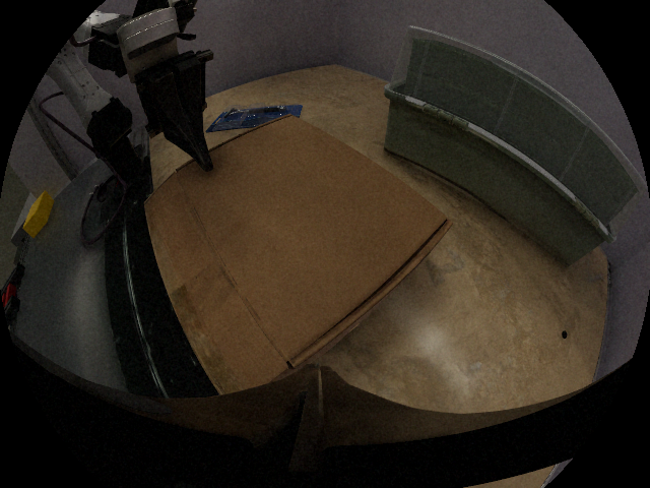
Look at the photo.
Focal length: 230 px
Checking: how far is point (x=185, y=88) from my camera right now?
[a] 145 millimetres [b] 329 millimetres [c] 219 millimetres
a
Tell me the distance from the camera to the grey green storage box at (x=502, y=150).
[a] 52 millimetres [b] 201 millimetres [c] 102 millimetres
b
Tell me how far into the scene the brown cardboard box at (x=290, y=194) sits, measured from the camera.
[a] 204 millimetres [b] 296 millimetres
a
